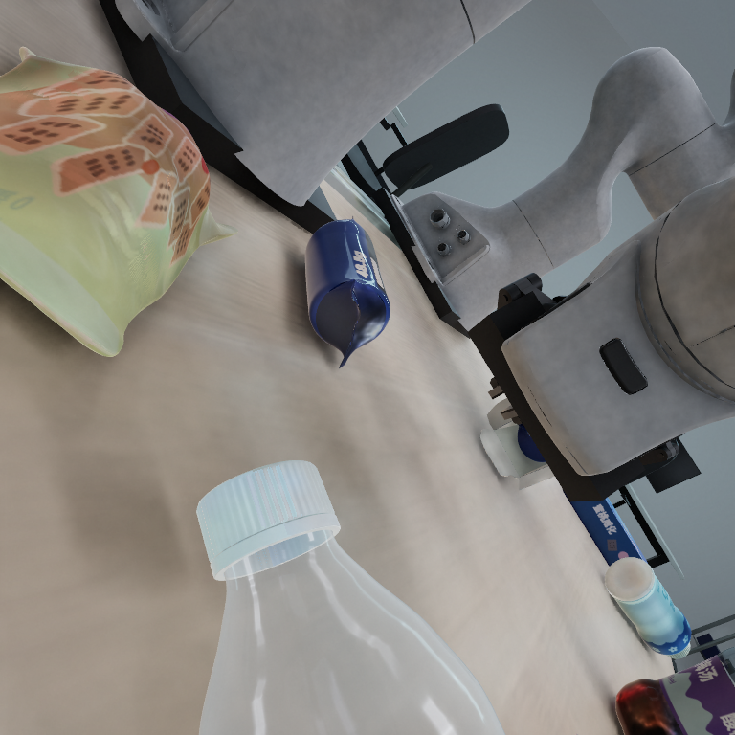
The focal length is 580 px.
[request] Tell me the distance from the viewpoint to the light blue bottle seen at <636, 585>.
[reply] Along the camera's viewing axis, the light blue bottle seen at <636, 585> is 0.747 m out.
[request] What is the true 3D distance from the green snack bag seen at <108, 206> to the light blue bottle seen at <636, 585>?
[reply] distance from the green snack bag seen at <108, 206> to the light blue bottle seen at <636, 585> is roughly 0.794 m
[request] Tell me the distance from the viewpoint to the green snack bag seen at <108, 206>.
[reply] Along the camera's viewing axis, the green snack bag seen at <108, 206> is 0.160 m out.
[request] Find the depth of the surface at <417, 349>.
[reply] From where the picture was taken, the surface at <417, 349> is about 0.532 m away.
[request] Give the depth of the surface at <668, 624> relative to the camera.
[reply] The z-distance from the camera to the surface at <668, 624> is 0.765 m.
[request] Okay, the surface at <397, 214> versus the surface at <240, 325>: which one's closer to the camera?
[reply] Of the surface at <240, 325> and the surface at <397, 214>, the one nearer the lens is the surface at <240, 325>.
